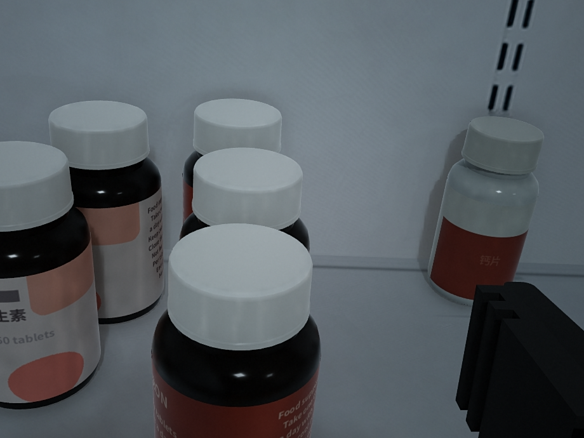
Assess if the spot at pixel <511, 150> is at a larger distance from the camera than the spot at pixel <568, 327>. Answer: Yes
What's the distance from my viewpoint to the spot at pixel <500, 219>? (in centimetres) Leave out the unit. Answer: 35.0
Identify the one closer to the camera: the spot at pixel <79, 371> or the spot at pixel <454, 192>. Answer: spot at pixel <79, 371>
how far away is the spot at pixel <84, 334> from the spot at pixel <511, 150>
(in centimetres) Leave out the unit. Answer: 23.7
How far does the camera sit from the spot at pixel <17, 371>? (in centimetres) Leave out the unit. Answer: 26.7
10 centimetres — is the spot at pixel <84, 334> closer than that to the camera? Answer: No
